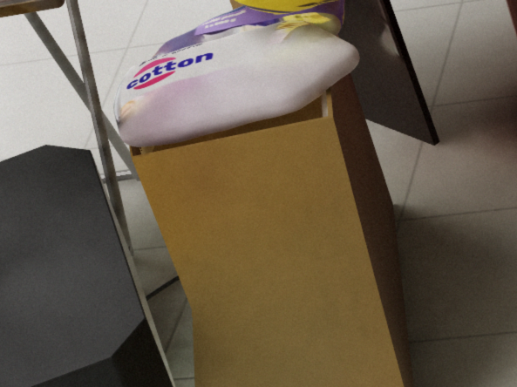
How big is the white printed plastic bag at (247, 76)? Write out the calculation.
True span ≈ 35.3 cm
Opposite edges: (114, 112), (356, 48)
Span in the image = √((356 - 114)² + (112 - 48)²) = 250 px
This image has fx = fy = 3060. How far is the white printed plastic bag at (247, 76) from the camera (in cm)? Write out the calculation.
Depth = focal length · true span / span in the image = 3060 · 35.3 / 250 = 432.1 cm
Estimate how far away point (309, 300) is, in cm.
422.0
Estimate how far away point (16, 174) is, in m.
4.633
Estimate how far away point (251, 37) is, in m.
4.337
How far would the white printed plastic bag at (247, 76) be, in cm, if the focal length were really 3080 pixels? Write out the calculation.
Depth = focal length · true span / span in the image = 3080 · 35.3 / 250 = 434.9 cm
